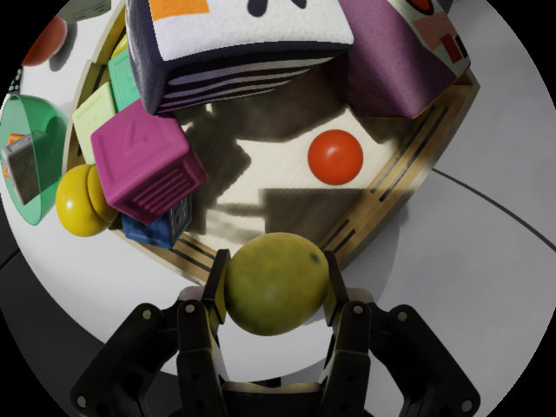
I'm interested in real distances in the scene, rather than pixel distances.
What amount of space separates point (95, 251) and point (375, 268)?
412 millimetres

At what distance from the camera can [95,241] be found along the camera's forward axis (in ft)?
0.706

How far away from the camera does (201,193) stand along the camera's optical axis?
0.181m

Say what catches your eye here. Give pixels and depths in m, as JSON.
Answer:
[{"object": "yellow lemon", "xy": [287, 280], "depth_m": 0.077}, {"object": "magenta cube", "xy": [152, 175], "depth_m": 0.083}, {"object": "toy tomato", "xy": [330, 153], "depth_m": 0.135}]

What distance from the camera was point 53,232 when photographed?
212 millimetres

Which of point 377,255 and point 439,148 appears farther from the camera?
point 377,255

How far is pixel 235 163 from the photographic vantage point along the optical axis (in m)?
0.170

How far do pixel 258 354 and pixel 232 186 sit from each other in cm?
35.5

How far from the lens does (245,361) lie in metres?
0.358

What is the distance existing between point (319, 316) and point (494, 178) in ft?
1.671

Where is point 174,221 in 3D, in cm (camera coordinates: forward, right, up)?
(14.9, -8.4, -1.0)

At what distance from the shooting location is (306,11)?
0.044 meters

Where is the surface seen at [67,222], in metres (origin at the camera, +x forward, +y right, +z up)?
(0.091, -0.155, -0.011)

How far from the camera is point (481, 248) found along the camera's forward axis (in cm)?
27.4

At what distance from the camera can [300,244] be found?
9.0cm

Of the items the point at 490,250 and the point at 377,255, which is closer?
the point at 377,255

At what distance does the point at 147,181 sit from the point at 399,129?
197 mm

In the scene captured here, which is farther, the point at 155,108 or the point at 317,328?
the point at 317,328
